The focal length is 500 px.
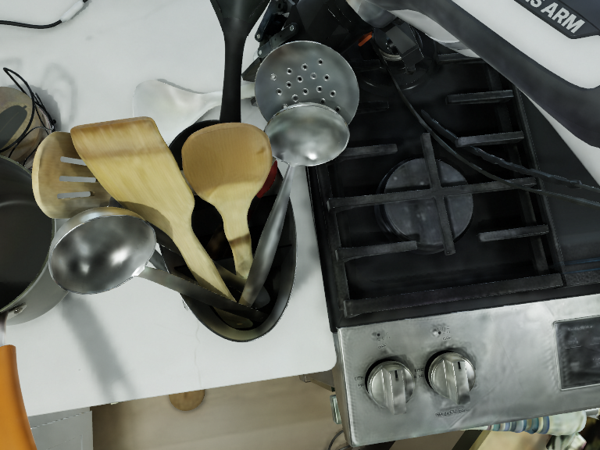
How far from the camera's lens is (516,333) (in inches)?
23.11

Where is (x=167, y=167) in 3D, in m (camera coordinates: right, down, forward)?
(-0.086, -0.037, 0.329)

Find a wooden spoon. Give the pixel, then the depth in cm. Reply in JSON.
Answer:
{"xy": [223, 156], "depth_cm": 33.1}

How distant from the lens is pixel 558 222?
23.73 inches

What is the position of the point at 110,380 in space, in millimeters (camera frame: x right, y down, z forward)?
(-205, 168, 546)

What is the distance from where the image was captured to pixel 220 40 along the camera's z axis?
66.3cm

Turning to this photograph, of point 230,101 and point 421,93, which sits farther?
point 421,93

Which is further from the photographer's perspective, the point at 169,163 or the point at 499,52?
the point at 169,163

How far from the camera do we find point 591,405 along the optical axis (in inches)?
23.51

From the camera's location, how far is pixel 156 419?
1384mm

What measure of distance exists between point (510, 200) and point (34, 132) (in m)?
0.590

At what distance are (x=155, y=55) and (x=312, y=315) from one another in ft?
1.264

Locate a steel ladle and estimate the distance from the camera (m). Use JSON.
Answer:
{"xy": [299, 126], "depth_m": 0.413}

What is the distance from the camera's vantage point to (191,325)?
0.567m

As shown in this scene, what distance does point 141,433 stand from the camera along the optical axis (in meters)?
1.372

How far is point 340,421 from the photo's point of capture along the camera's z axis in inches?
26.74

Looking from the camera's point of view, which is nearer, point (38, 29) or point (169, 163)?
point (169, 163)

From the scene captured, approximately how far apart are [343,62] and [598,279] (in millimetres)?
413

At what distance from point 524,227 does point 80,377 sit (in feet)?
1.730

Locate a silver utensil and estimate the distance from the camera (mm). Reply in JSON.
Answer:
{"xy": [94, 256], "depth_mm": 374}

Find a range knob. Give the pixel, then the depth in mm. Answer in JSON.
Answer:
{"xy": [392, 383], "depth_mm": 529}

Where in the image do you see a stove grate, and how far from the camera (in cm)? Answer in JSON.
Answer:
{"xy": [429, 296], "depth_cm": 56.0}

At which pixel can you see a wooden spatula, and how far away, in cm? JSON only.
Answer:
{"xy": [134, 172], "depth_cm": 33.3}
